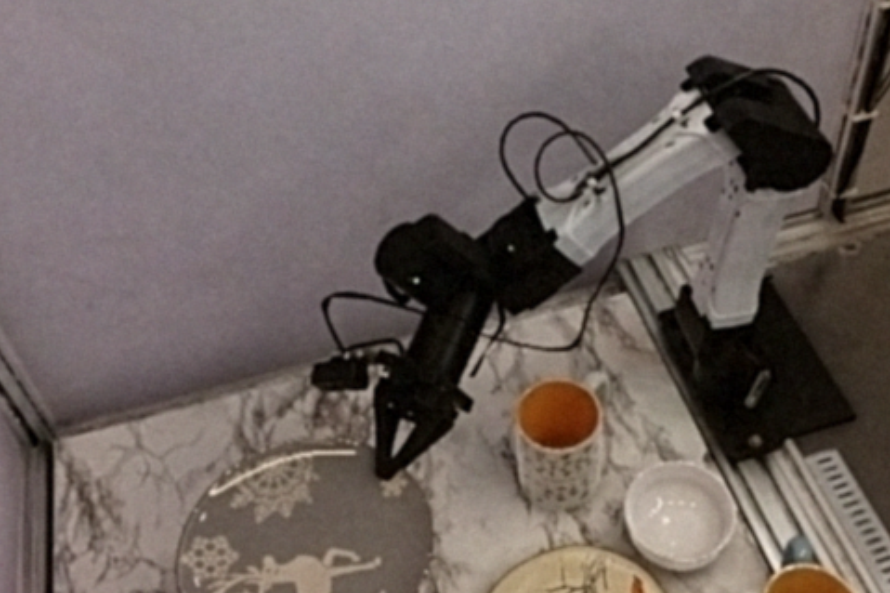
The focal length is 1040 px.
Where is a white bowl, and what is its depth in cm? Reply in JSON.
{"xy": [701, 508], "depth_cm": 107.6}
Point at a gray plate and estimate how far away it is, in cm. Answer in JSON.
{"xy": [262, 592], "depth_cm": 85.4}
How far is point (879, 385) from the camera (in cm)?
119.1
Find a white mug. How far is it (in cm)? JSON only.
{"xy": [554, 473], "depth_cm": 104.0}
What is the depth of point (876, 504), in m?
1.088
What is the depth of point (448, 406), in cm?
93.0
